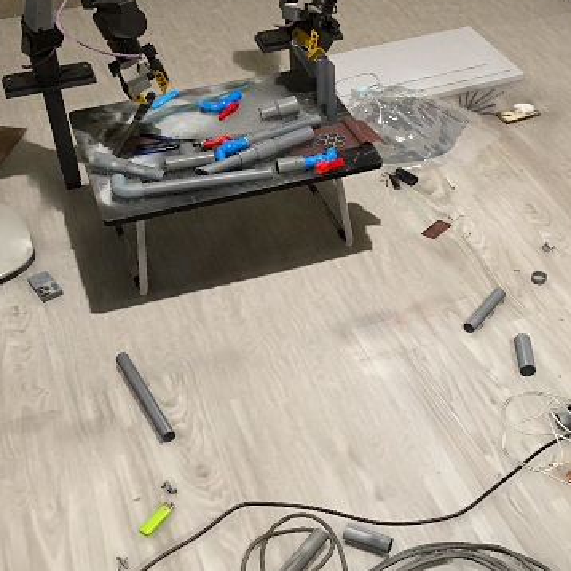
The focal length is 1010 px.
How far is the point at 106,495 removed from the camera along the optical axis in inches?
72.99

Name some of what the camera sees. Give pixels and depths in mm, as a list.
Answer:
- clear plastic bag (393, 117): 2630 mm

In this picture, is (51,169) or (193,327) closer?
(193,327)

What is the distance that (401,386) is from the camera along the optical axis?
2.03 m

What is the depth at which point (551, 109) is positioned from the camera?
285.1 centimetres

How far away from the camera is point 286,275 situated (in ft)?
7.64

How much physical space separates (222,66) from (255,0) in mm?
465

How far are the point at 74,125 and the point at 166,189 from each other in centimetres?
38.1

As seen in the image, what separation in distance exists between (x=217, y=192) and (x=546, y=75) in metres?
1.35

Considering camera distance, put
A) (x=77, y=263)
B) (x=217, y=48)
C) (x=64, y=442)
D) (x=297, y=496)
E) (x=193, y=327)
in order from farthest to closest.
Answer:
(x=217, y=48), (x=77, y=263), (x=193, y=327), (x=64, y=442), (x=297, y=496)

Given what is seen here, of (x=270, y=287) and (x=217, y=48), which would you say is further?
(x=217, y=48)

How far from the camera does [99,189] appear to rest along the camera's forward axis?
213.5 centimetres

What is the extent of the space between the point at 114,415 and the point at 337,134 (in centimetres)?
77.5

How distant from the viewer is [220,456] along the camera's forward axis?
75.19 inches

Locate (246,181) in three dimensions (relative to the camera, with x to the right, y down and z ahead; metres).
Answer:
(-0.079, -0.213, 2.110)

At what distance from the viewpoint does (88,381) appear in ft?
6.85

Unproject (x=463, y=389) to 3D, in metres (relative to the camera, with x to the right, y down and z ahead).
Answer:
(0.358, 0.210, 2.011)

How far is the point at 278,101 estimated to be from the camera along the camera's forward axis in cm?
230.1
